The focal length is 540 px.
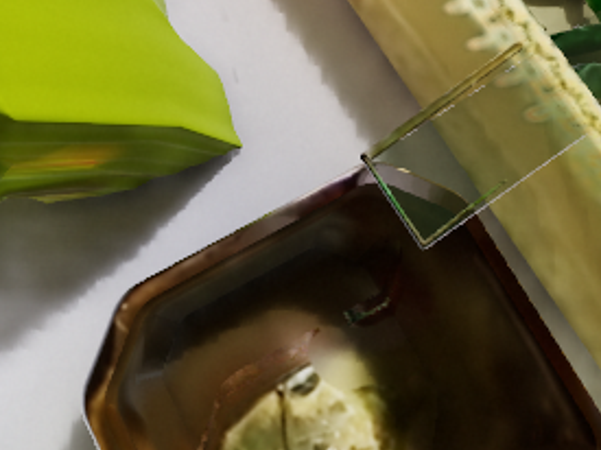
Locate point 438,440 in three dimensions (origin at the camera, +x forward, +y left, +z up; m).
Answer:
(0.211, -0.045, -0.077)

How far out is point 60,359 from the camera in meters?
0.192

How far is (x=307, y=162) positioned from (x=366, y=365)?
0.266 feet

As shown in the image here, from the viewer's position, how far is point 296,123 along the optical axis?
225 millimetres

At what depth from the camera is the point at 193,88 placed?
178mm

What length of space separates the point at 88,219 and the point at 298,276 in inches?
3.35

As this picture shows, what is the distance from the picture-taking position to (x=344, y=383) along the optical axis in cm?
20.8

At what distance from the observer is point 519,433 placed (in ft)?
0.609

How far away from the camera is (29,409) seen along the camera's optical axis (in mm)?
187

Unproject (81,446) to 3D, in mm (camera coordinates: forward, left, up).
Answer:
(191, 84, -84)

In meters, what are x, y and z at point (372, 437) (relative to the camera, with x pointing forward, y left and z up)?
(0.208, -0.022, -0.077)

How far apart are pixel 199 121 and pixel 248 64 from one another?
0.059 m

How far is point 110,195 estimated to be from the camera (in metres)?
0.204

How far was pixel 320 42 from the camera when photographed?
23.1cm

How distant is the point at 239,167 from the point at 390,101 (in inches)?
2.67

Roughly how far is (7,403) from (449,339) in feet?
0.532

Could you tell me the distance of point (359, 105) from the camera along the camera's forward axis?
0.760 ft
